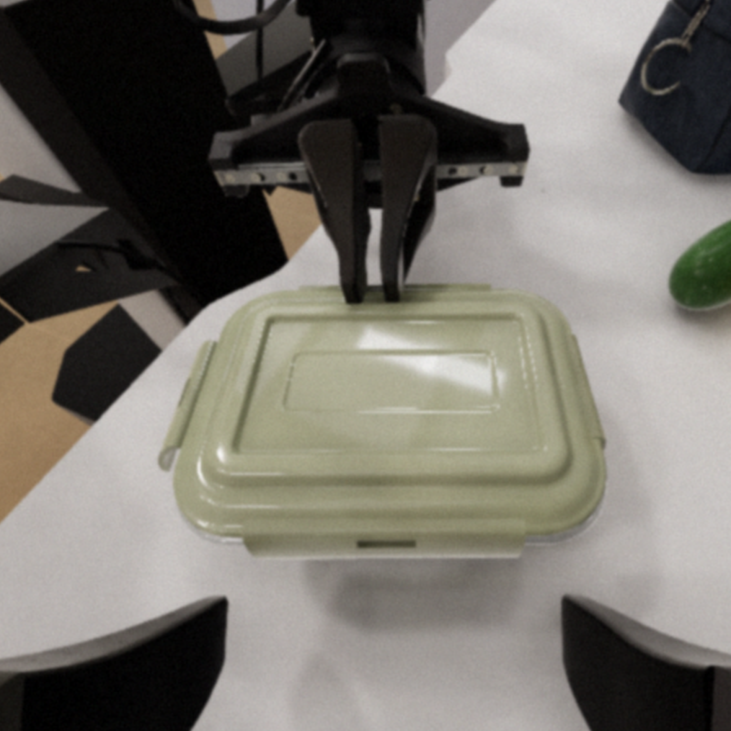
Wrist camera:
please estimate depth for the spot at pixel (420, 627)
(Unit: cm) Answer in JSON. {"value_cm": 14.6}
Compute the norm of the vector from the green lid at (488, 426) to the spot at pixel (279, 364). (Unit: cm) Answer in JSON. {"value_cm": 7.7}
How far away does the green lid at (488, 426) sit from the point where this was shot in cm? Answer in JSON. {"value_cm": 12.6}
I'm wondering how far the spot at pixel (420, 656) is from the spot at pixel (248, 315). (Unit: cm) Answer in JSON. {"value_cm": 14.5}
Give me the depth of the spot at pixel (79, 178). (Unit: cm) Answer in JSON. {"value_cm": 44.5}
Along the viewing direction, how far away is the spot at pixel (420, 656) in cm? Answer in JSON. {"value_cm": 14.0}
